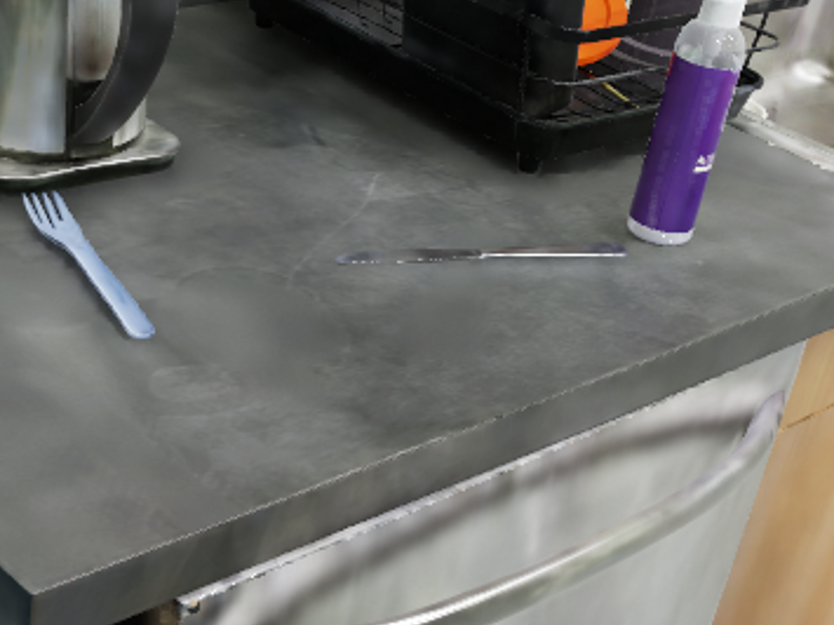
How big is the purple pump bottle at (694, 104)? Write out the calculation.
Physical span ≈ 15.4 cm
Edges: (656, 244), (716, 28)
Span in the image = √((716 − 656)² + (244 − 28)²) = 224 px
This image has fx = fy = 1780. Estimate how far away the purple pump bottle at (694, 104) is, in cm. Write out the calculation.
Depth = focal length × physical span / span in the image = 1780 × 15.4 / 224 = 122.4 cm
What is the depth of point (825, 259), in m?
1.285
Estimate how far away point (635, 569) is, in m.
1.254
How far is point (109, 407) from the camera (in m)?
0.972
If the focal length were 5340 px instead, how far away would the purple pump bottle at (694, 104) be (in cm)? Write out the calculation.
Depth = focal length × physical span / span in the image = 5340 × 15.4 / 224 = 367.1 cm
